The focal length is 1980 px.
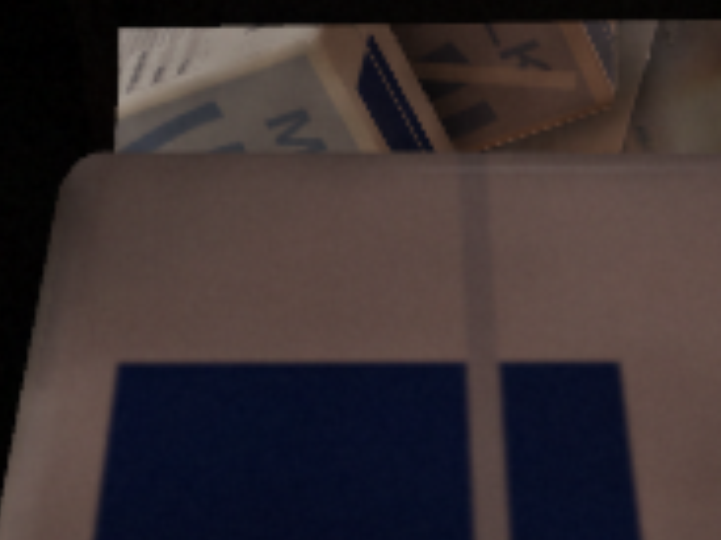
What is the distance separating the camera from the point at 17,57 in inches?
5.13

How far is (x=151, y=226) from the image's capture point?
0.302 feet

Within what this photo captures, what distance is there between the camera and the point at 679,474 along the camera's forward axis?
8.0cm

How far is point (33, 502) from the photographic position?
0.08 meters

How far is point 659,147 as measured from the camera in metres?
0.41

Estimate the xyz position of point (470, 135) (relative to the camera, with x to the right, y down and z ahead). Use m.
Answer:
(0.025, -0.030, 0.440)

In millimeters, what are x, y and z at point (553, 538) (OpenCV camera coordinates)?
(8, 11, 78)

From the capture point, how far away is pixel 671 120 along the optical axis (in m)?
0.42

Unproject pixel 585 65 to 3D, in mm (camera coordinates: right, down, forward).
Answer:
(48, -44, 425)

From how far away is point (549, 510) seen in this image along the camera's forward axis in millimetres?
79

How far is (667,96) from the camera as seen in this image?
0.43m

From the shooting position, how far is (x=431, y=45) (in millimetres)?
427
